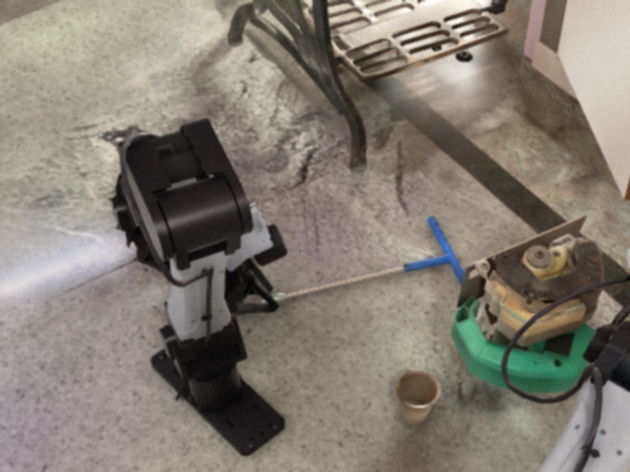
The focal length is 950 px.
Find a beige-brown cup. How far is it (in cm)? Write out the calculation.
Location: (415, 402)
Edges: (416, 423), (419, 371)
Span in the image = √((419 - 416)² + (423 - 371)²) = 52 px
Physical span ≈ 6.7 cm
Distance = focal length × physical span / span in the image = 950 × 6.7 / 52 = 122.4 cm
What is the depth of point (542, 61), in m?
1.517
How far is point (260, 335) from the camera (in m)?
1.290
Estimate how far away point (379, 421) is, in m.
1.209
